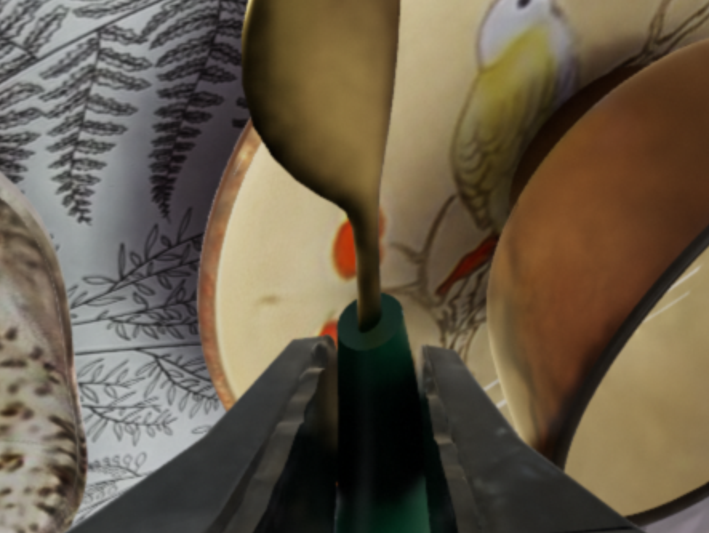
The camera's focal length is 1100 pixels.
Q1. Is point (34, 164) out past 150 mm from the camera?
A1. Yes

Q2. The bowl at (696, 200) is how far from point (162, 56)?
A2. 102 mm

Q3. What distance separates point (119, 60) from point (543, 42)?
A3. 95 mm

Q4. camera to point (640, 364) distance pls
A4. 302 mm

